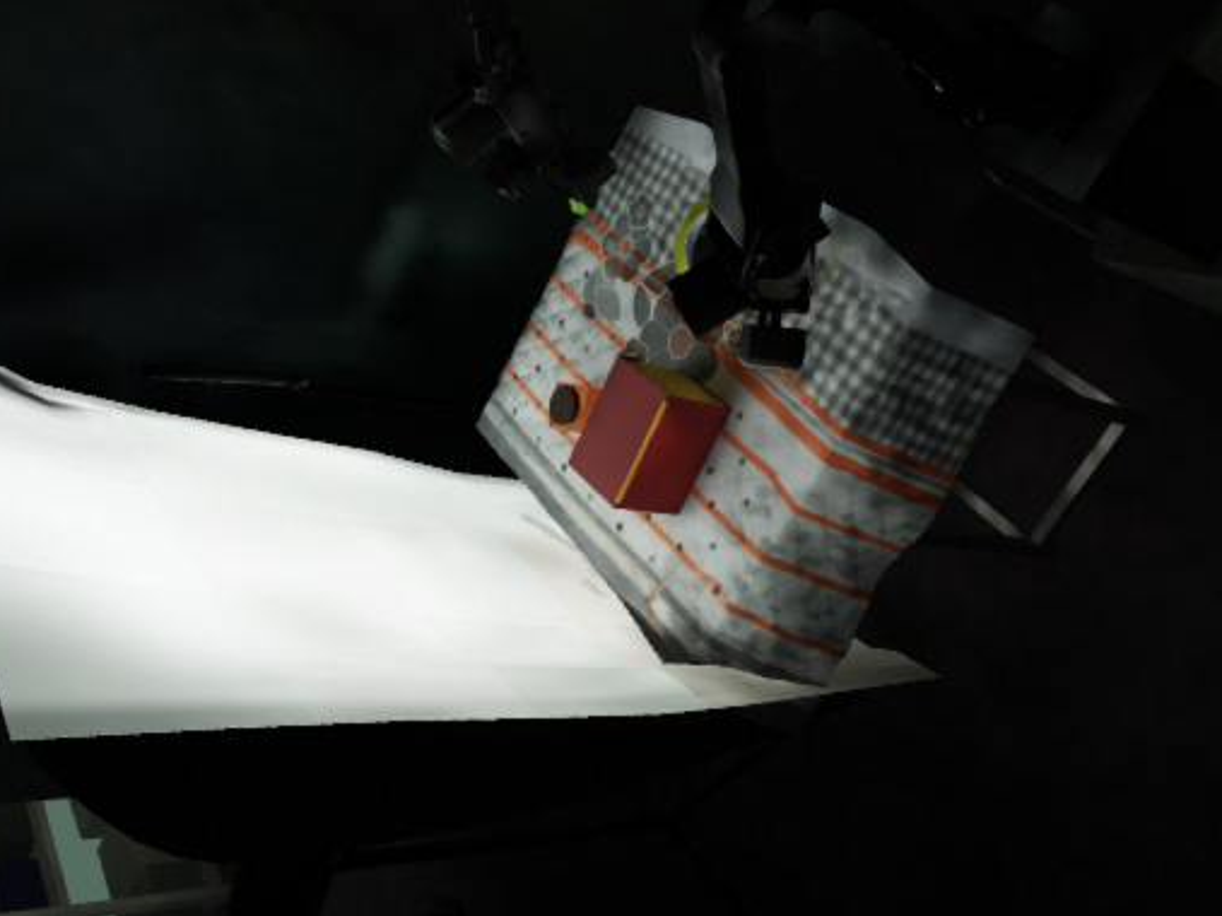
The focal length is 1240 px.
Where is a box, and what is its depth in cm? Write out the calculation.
Position in the image: (671, 437)
Edges: (590, 410), (703, 466)
Apparent span = √((703 − 590)² + (466 − 410)²) = 126 px
Physical span ≈ 13.9 cm
Distance from the camera = focal length × physical span ÷ apparent span = 1240 × 13.9 ÷ 126 = 136.8 cm
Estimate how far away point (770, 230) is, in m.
1.022
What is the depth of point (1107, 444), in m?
1.736
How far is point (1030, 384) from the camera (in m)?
1.542
